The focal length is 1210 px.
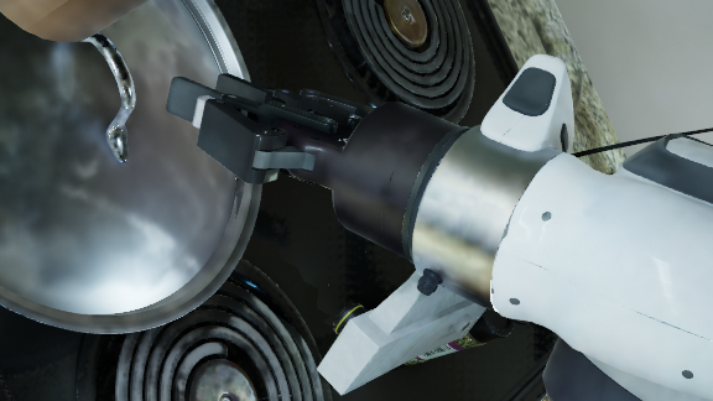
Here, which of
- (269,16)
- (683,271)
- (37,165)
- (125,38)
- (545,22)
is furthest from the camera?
(545,22)

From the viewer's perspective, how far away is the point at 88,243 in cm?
73.4

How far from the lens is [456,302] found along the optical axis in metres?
0.671

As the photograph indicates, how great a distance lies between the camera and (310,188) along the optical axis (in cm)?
99.6

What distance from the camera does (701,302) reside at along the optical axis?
528 millimetres

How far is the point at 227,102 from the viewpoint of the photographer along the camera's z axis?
25.66 inches

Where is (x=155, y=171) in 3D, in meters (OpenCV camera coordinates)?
(-0.130, -0.019, 0.785)

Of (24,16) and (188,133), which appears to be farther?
(188,133)

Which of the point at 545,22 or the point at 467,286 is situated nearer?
the point at 467,286

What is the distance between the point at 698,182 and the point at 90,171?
1.194ft

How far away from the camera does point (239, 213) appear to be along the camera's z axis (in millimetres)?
844

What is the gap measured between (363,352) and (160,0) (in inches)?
14.03

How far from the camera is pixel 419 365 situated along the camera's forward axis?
1030 millimetres

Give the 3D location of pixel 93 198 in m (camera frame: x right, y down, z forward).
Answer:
(-0.161, -0.001, 0.741)

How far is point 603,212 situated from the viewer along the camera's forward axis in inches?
21.96

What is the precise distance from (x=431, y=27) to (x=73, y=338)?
0.548m

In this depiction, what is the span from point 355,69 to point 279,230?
0.204m
